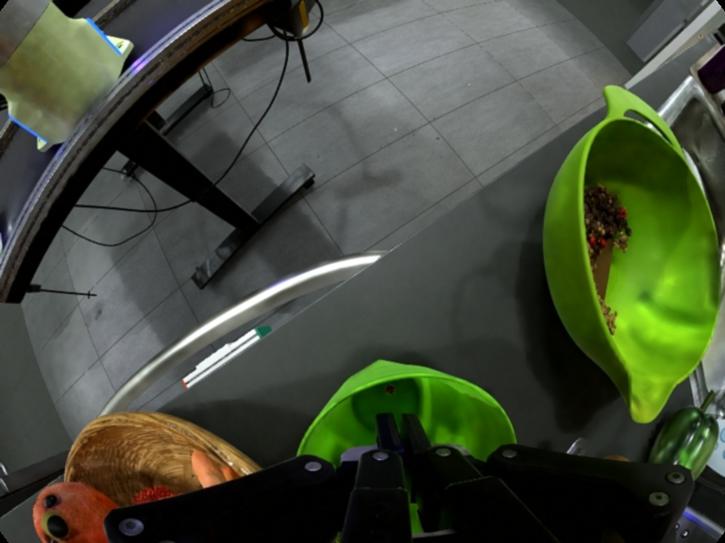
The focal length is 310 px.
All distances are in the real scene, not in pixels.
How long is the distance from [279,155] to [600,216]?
1.149 m

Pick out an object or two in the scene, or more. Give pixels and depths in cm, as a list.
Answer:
- green bowl (670, 287): 17.7 cm
- green vegetable (665, 436): 16.8 cm
- curved silver handle (181, 344): 28.5 cm

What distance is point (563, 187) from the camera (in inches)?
5.78

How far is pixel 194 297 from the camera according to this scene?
105.8cm

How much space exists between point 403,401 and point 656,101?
0.530 meters

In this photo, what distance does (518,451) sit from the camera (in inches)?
2.66

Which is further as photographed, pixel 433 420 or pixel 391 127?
pixel 391 127

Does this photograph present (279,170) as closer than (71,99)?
No

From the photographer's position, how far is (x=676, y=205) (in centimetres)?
16.5

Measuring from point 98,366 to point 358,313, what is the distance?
1.518m

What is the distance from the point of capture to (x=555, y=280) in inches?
6.25

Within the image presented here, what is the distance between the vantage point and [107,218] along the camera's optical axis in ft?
3.593

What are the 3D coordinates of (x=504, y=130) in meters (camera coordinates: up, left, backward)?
(0.623, -0.627, -1.161)

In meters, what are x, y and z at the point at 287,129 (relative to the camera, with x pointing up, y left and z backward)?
(0.583, 0.308, -1.146)

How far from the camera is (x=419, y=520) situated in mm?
68

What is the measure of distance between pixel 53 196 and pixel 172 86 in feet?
0.643

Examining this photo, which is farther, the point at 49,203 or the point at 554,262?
the point at 49,203

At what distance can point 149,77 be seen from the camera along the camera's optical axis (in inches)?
9.26
